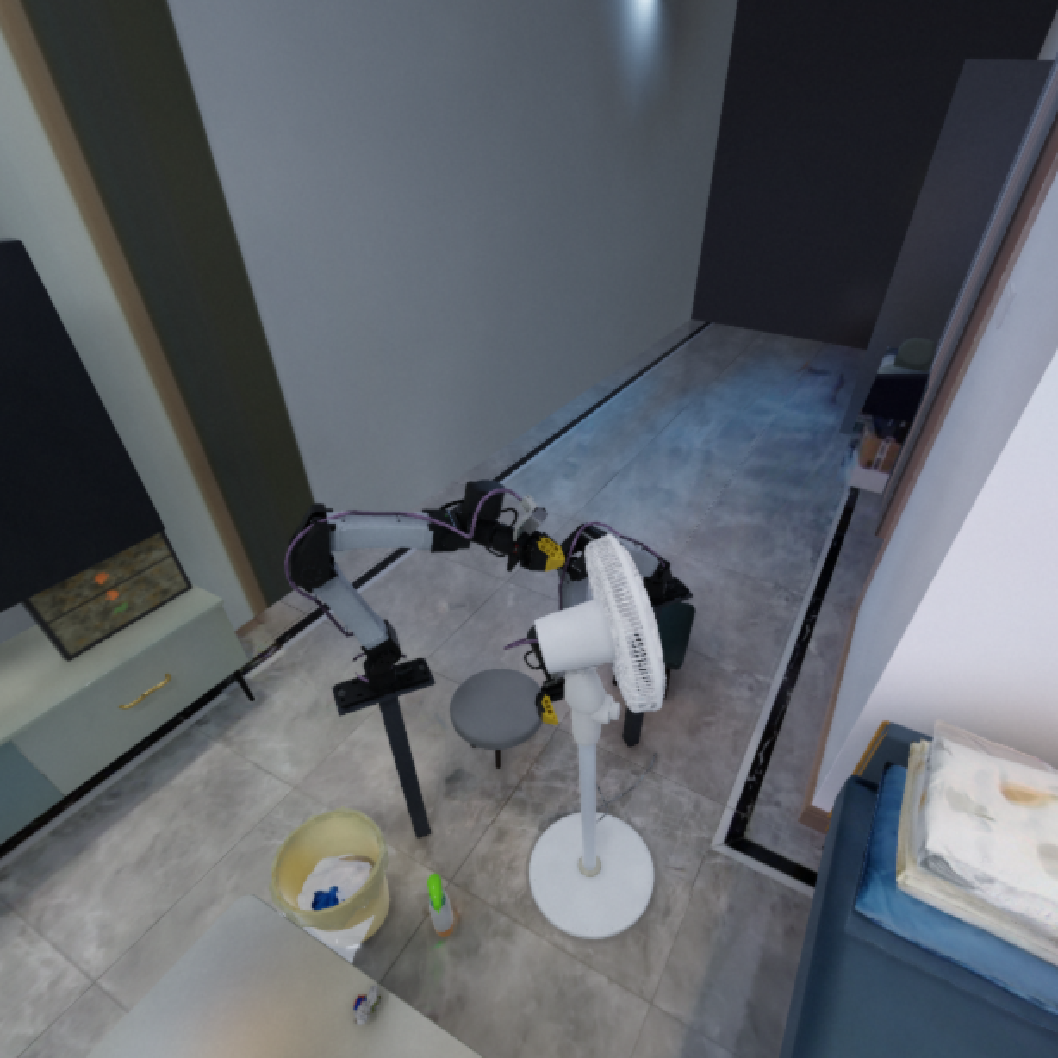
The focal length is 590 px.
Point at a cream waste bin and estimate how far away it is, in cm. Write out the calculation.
Pixel: (354, 910)
Edge pixels: (275, 856), (387, 882)
Apparent span = √((387 − 275)² + (882 − 856)²) = 115 px
True span ≈ 26.9 cm
Distance = focal length × true span ÷ apparent span = 590 × 26.9 ÷ 115 = 138.0 cm
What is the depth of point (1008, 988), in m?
1.076
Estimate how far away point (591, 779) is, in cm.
134.9
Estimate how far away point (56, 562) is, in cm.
146.4
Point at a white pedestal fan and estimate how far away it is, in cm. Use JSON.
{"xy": [605, 900], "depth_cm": 157.9}
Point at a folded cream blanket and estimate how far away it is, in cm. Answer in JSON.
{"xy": [924, 888], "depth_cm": 108.8}
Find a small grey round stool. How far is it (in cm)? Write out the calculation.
Pixel: (490, 695)
Edge pixels: (466, 740), (529, 677)
Apparent span = √((529 − 466)² + (740 − 677)²) = 89 px
True span ≈ 27.6 cm
Distance = focal length × true span ÷ apparent span = 590 × 27.6 ÷ 89 = 183.0 cm
